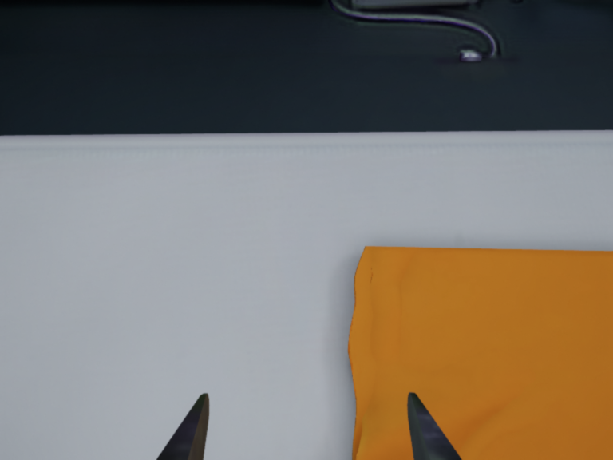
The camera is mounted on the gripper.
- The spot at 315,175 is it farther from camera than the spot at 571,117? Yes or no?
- No.
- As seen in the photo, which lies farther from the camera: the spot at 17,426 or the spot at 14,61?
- It would be the spot at 14,61.
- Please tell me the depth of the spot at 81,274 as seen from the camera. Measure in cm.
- It's about 29.3 cm away.
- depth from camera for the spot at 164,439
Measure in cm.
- The camera is 25.5 cm from the spot at 164,439.
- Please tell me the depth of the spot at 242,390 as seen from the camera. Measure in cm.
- I'd say 26.5 cm.
